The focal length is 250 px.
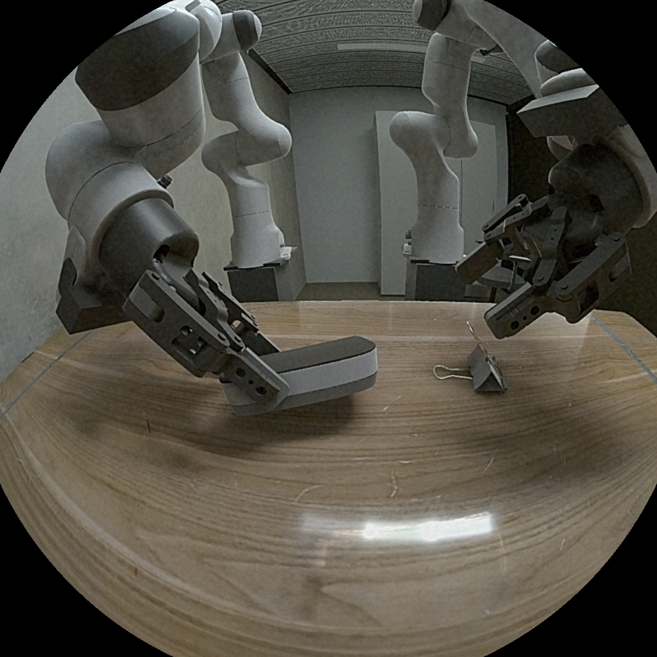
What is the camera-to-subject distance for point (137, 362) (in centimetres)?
27.5

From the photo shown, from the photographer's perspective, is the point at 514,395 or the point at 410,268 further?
the point at 410,268

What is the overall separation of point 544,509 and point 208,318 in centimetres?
25.5

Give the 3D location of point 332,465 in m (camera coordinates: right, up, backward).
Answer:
(0.003, -0.095, -0.155)

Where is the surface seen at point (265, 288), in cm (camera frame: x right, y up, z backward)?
(-16.9, 10.8, -65.1)

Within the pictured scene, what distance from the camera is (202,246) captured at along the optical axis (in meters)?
1.10

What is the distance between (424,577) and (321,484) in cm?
9.1

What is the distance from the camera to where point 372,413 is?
0.20m

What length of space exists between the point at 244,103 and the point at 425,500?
2.404 ft

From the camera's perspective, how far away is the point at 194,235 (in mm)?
155

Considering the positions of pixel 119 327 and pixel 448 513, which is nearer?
pixel 448 513

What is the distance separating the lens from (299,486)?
0.466ft

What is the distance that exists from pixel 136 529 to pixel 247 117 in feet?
2.35

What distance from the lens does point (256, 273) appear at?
0.63 meters

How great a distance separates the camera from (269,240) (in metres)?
0.62

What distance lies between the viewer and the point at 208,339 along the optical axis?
11.3 centimetres

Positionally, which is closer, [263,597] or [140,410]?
[263,597]
